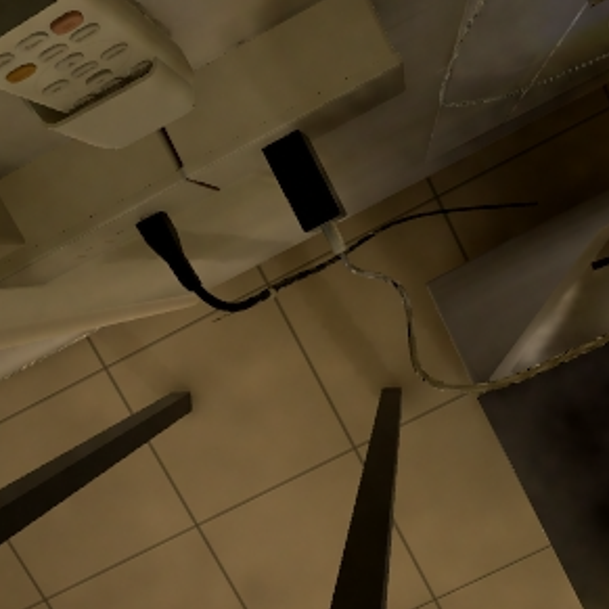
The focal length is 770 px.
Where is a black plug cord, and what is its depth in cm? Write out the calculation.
Pixel: (162, 241)
Edges: (148, 215), (194, 289)
Size in the image = sqrt((194 - 148)^2 + (289 - 215)^2) = 87 px
Physical size ≈ 4.7 cm
Depth = focal length * physical size / size in the image = 770 * 4.7 / 87 = 41.6 cm
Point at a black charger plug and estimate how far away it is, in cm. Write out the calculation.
Pixel: (312, 199)
Edges: (281, 138), (340, 252)
Size in the image = sqrt((340 - 281)^2 + (252 - 138)^2) = 128 px
Physical size ≈ 6.6 cm
Depth = focal length * physical size / size in the image = 770 * 6.6 / 128 = 39.7 cm
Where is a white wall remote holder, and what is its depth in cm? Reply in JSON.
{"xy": [130, 114], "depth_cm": 31.1}
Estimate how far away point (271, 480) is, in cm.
172.1
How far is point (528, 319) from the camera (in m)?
0.450
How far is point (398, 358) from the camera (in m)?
1.671
